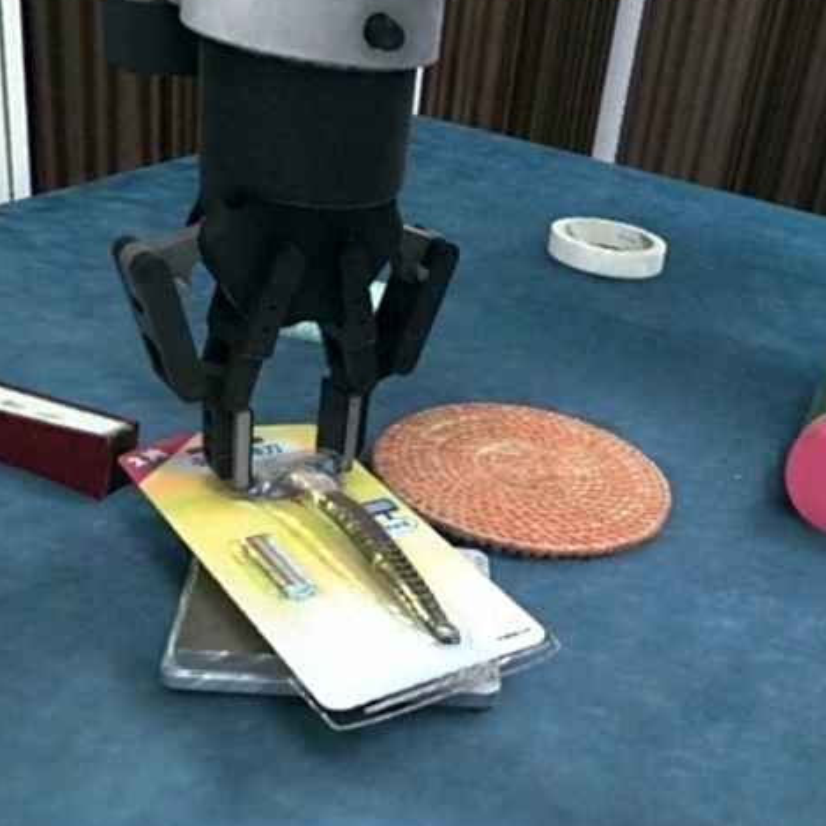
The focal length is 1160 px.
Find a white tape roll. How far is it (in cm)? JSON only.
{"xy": [573, 240], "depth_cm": 96.4}
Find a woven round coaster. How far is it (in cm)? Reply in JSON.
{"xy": [589, 486], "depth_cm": 61.6}
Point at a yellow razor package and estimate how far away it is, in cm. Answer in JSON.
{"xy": [337, 613], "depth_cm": 42.4}
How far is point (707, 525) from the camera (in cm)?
61.5
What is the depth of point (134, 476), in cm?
47.9
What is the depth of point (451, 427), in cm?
65.0
